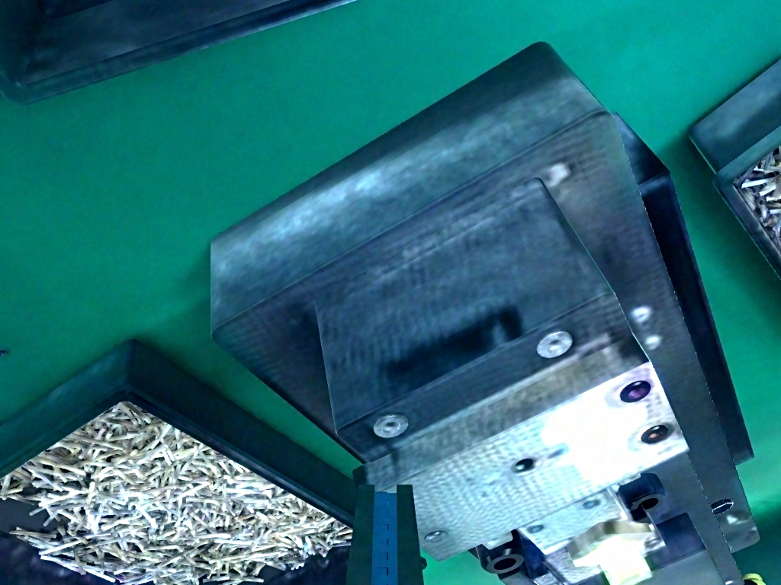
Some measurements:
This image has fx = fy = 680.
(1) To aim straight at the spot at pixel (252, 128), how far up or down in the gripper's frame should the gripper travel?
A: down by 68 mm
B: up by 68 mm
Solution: B
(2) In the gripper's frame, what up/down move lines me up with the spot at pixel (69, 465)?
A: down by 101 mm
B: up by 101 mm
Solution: A
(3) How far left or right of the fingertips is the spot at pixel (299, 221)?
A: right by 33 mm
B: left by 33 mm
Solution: B
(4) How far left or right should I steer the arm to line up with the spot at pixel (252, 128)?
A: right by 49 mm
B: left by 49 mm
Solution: B
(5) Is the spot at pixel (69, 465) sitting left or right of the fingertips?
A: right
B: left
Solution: B
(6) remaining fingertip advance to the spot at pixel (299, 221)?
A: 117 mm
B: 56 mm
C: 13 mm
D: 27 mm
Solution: A
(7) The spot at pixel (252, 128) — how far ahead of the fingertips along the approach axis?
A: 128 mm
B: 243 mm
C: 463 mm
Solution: A
